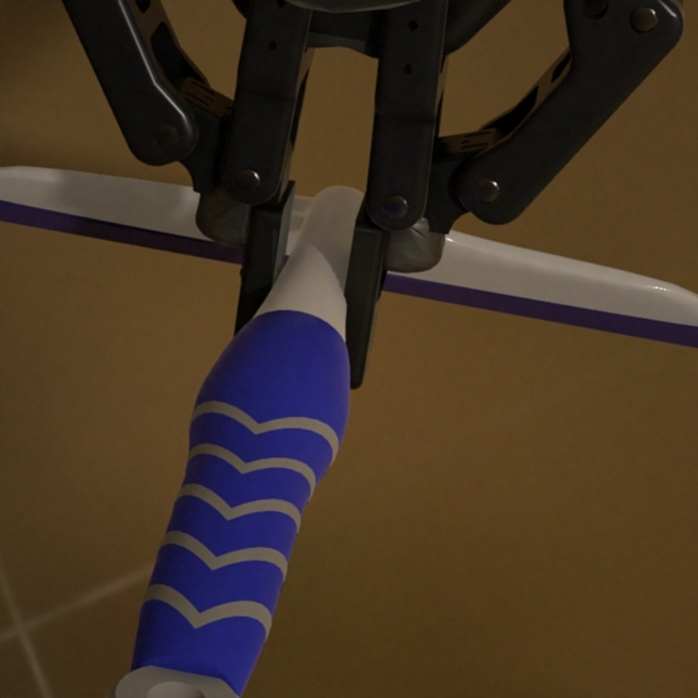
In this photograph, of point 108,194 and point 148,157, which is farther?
point 108,194

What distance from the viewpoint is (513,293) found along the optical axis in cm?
67.2

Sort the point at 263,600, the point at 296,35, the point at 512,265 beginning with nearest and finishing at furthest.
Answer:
1. the point at 263,600
2. the point at 296,35
3. the point at 512,265

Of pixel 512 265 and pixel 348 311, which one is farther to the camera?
pixel 512 265

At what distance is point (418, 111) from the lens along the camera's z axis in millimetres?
564

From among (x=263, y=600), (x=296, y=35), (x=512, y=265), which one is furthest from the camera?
(x=512, y=265)

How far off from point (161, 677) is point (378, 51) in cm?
15.9

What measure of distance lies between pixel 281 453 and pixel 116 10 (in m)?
0.107

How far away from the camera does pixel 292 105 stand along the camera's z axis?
1.873 feet

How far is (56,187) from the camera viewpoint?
66.8 centimetres

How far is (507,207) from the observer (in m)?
0.574

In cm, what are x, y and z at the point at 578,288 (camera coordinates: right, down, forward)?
(5.4, -1.4, 66.3)

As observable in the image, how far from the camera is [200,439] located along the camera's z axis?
1.716 ft

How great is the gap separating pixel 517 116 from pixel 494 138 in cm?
1.0

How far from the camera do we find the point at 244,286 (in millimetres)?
589

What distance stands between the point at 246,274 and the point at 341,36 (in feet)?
0.182

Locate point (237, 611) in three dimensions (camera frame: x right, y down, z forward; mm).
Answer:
(-19, 44, 476)

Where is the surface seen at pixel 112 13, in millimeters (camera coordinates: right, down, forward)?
(-48, -68, 567)

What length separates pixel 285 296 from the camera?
0.576m

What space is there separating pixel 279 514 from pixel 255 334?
0.063 m

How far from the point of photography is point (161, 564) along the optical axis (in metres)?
0.488

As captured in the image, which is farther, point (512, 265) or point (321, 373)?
point (512, 265)

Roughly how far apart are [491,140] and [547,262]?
81 mm
